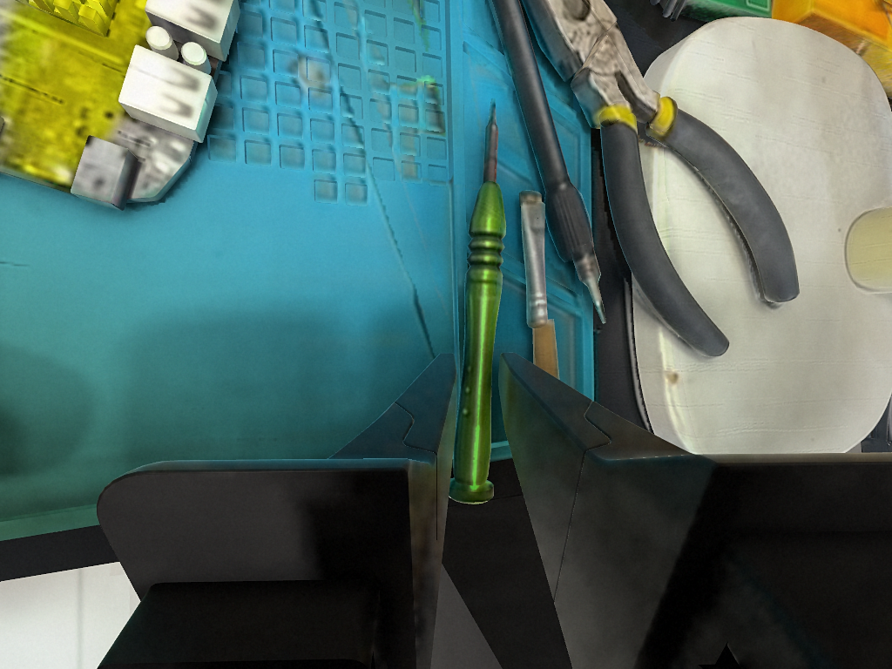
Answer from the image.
teleop check: sideways distance from claw to the needle nose pliers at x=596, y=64? Reply in plain English.
Answer: 36 mm right or so.
What move in the plane at right angles to the fingers makes the tool tip face the brush head-on? Reply in plain English.
Answer: Jog 17 mm right and 35 mm up.
Calculate the gripper-frame translation, excluding approach, that aligns the gripper with the surface at x=471, y=219. Reply in plain English.
Answer: That's 1 mm left and 39 mm up.
left or right of the gripper, the black precision screwdriver located at x=550, y=159? Reply in plain English.
Answer: I'd say right.
How far ahead along the tool axis is the needle nose pliers from the TCP? Reply in plain English.
Answer: Approximately 39 mm.
What depth does the camera see the black precision screwdriver located at x=550, y=159 at? Reply in plain English.
Answer: Depth: 118 mm.
Does the surface at x=886, y=263 appear on the right-hand side relative to the gripper? Yes or no?
Answer: yes
